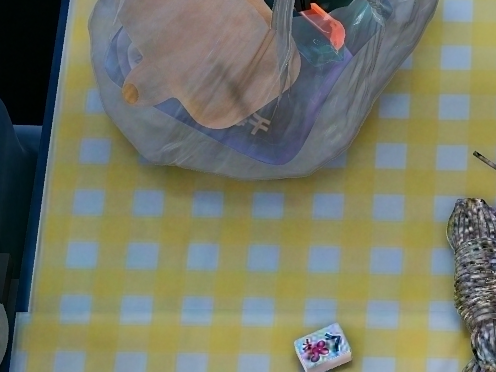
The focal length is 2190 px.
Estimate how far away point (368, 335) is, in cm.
191.4
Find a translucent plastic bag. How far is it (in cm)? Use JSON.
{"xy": [279, 120], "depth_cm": 190.0}
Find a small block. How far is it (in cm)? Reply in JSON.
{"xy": [314, 350], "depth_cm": 188.7}
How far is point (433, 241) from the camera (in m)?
1.956
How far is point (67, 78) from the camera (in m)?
2.066
